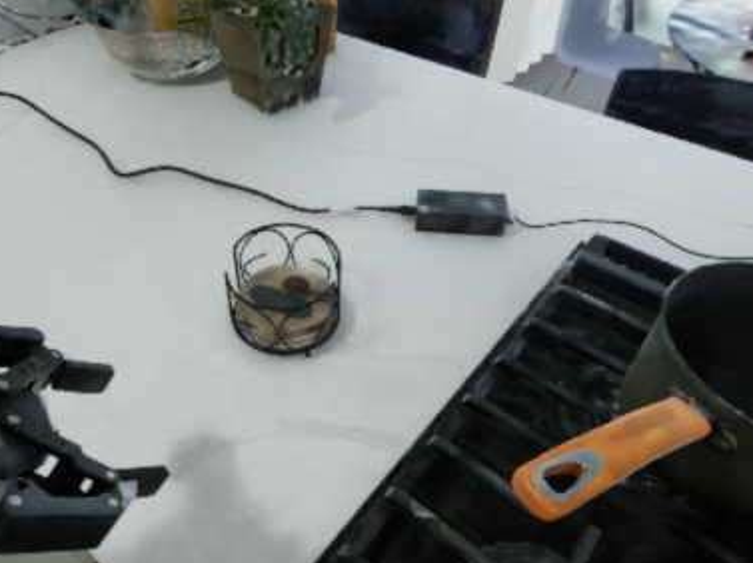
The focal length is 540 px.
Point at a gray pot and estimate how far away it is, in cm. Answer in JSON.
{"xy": [742, 380], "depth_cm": 47.4}
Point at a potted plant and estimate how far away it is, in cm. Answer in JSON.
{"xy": [272, 56], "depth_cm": 79.8}
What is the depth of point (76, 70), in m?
1.01
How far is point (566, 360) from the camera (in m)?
0.56
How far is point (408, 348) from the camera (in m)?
0.55
